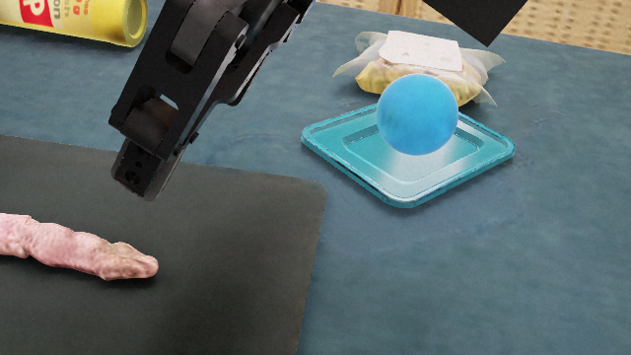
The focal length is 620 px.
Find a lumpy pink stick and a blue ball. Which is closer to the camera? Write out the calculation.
Lumpy pink stick: at (50, 249), depth ≈ 34.6 cm
Blue ball: at (427, 121), depth ≈ 45.2 cm
Comparison: 34.6 < 45.2
Closer to the camera: lumpy pink stick
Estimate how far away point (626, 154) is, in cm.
53.1
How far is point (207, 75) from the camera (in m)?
0.198
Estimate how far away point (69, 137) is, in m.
0.472
